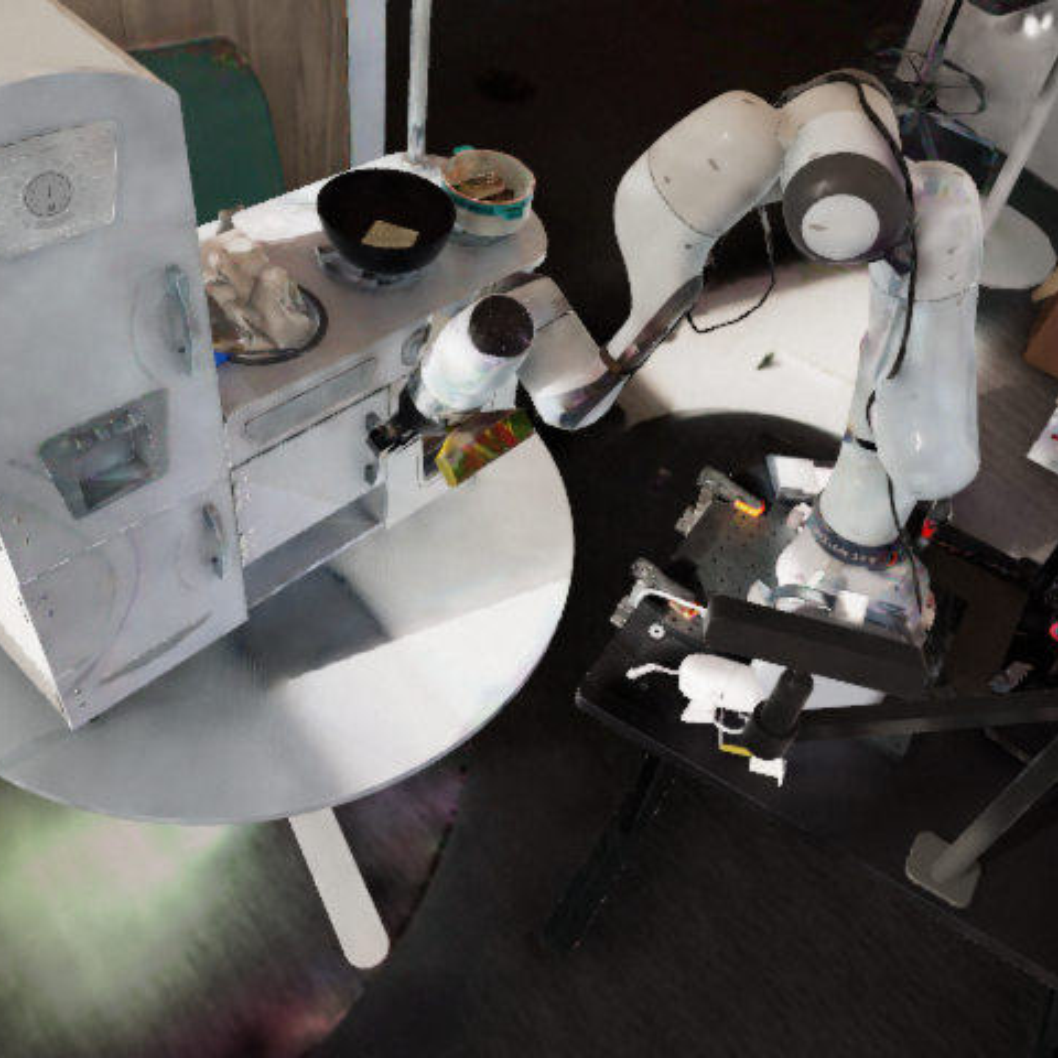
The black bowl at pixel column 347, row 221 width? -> 0.17 m
